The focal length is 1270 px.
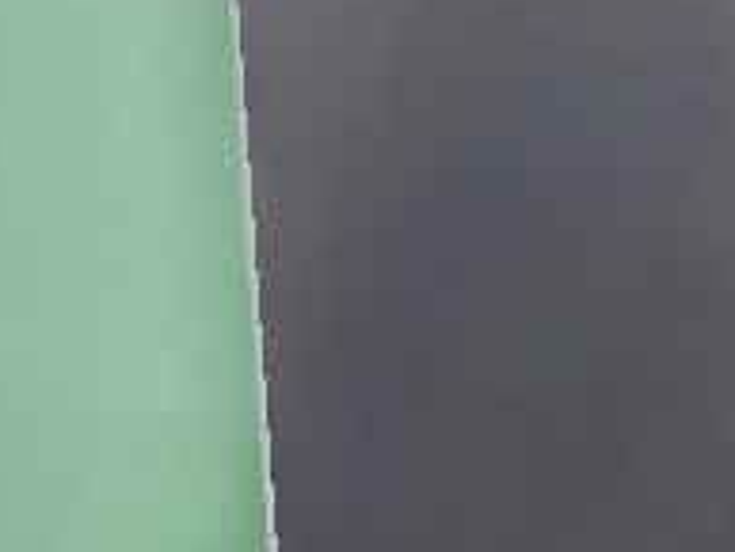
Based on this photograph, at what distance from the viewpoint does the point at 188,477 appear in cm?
14.0

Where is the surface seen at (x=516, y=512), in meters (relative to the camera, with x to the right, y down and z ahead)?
(0.015, 0.025, 0.131)

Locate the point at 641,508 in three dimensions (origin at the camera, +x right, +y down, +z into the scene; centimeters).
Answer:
(2.9, 2.4, 13.0)

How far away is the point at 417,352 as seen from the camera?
0.421 feet

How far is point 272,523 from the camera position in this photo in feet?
0.440

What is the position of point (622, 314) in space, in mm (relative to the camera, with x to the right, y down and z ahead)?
(26, 4, 126)

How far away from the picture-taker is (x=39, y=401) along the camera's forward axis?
13.9 cm

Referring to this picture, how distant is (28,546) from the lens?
0.143 m

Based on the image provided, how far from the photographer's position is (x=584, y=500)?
0.130 metres

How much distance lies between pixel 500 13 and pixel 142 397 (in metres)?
0.055

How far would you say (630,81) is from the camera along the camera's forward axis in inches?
4.75

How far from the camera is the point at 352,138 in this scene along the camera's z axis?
4.90 inches

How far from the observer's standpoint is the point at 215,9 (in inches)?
5.06
